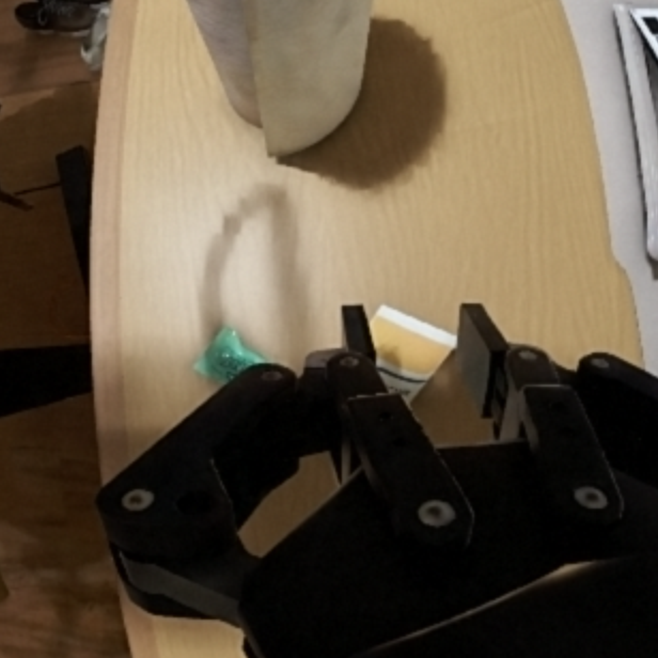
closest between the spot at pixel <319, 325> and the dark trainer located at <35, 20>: the spot at pixel <319, 325>
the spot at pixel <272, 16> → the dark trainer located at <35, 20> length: 130 cm
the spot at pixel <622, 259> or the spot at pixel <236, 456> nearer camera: the spot at pixel <236, 456>
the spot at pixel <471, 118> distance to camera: 35 cm
